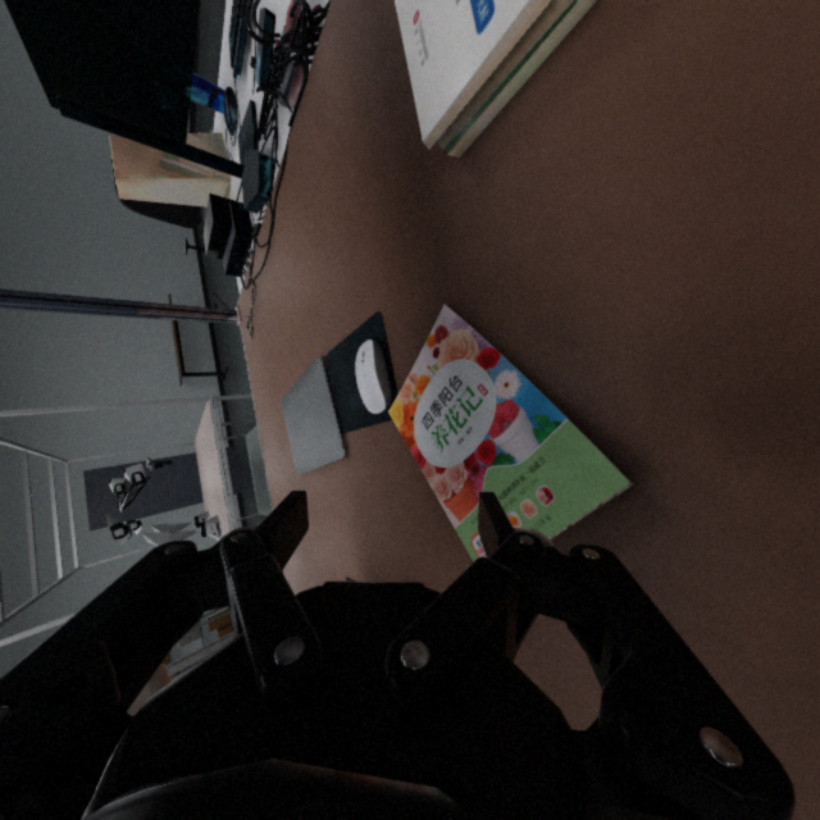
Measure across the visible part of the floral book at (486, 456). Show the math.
True span ≈ 23.9 cm
Edges: (407, 377), (561, 531)
Span in pixels = √((561 - 407)² + (531 - 377)²) = 218 px
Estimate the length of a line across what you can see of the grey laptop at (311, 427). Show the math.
True span ≈ 21.2 cm
Edges: (300, 376), (321, 466)
Span in pixels = √((321 - 300)² + (466 - 376)²) = 92 px
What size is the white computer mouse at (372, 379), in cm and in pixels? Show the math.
True span ≈ 11.0 cm
Edges: (365, 342), (379, 413)
Span in pixels = √((379 - 365)² + (413 - 342)²) = 72 px
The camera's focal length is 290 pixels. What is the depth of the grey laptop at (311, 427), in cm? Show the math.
Distance = focal length · true span / span in pixels = 290 · 21.2 / 92 = 66.8 cm
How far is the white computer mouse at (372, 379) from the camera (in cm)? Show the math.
Distance = focal length · true span / span in pixels = 290 · 11.0 / 72 = 44.3 cm
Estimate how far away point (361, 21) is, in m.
0.401
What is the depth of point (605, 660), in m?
0.077
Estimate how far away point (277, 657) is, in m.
0.058
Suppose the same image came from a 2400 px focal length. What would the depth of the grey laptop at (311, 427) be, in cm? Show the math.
Distance = focal length · true span / span in pixels = 2400 · 21.2 / 92 = 553.0 cm
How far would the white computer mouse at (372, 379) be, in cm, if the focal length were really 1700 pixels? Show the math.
Distance = focal length · true span / span in pixels = 1700 · 11.0 / 72 = 259.7 cm
